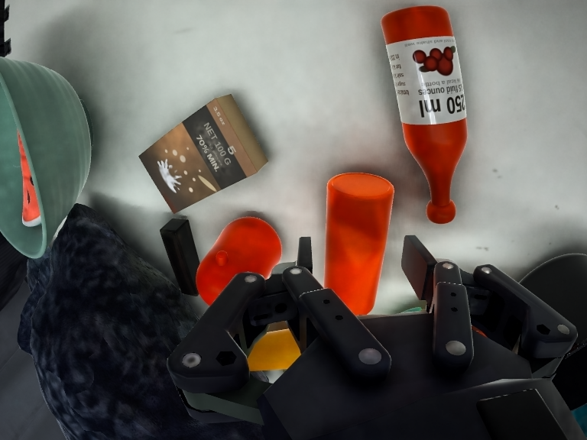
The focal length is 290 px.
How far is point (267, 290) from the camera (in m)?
0.117
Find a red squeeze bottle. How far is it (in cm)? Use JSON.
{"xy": [355, 196], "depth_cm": 13.8}
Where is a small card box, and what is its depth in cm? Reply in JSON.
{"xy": [209, 165], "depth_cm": 16.6}
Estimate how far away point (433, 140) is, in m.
0.116
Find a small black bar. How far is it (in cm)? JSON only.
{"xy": [187, 266], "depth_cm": 21.8}
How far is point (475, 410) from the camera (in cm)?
3.2
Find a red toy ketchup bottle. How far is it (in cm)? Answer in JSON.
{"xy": [426, 97], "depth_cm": 10.8}
